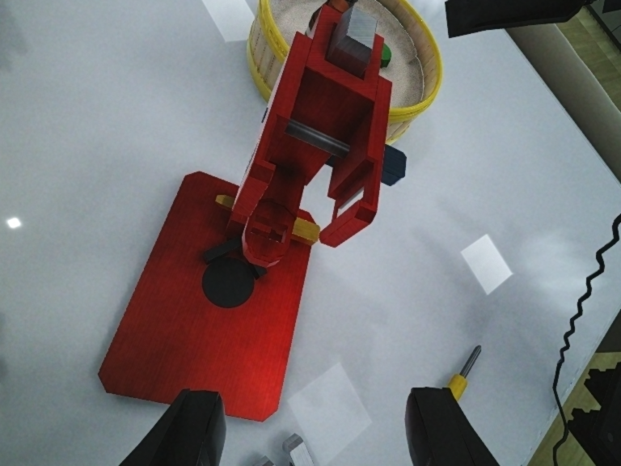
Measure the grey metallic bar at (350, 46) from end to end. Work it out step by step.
Actual size ≈ 2.2 cm
Edge pixels: (340, 68), (367, 14)
Size in pixels = √((367 − 340)² + (68 − 14)²) = 60 px
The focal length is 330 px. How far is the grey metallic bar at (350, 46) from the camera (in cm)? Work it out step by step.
Depth = focal length × actual size ÷ size in pixels = 330 × 2.2 ÷ 60 = 12.1 cm
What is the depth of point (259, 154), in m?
0.097
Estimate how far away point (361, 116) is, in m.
0.133
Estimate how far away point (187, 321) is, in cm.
23.7
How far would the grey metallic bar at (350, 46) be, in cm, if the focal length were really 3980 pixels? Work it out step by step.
Depth = focal length × actual size ÷ size in pixels = 3980 × 2.2 ÷ 60 = 145.9 cm
